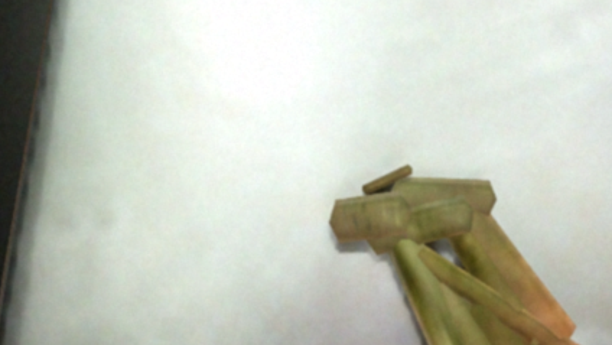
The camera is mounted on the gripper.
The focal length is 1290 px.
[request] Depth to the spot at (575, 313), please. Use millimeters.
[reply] 158 millimeters
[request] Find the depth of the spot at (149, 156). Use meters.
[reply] 0.163 meters
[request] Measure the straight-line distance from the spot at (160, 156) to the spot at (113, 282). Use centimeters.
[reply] 1.7 centimeters
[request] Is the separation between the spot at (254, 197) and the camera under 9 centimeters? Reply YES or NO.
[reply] NO
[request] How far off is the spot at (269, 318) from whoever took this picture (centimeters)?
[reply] 15.9 centimeters
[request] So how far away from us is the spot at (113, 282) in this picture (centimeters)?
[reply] 16.0 centimeters
